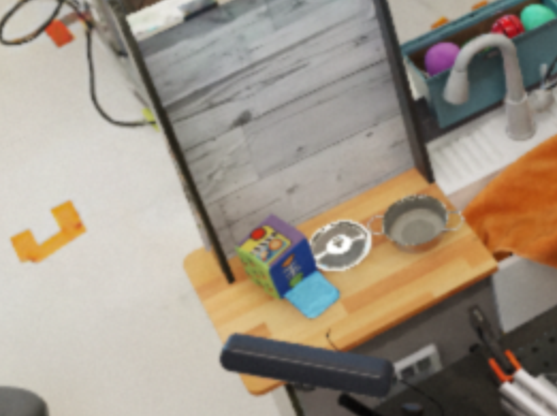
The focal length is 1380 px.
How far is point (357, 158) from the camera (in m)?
2.10
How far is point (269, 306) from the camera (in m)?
2.01
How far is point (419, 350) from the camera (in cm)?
204.7
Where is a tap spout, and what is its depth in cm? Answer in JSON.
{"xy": [457, 94], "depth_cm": 205.9}
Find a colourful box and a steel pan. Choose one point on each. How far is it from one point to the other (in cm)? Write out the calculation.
Colourful box: pixel (282, 269), depth ≈ 198.3 cm
Steel pan: pixel (410, 225), depth ≈ 208.1 cm
Offset across the image ≈ 19.0 cm
Depth offset = 208.1 - 198.3 = 9.8 cm
Total distance = √(offset across the image² + depth offset²) = √(19.0² + 9.8²) = 21.4 cm
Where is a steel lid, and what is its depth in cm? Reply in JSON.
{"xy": [351, 242], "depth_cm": 207.2}
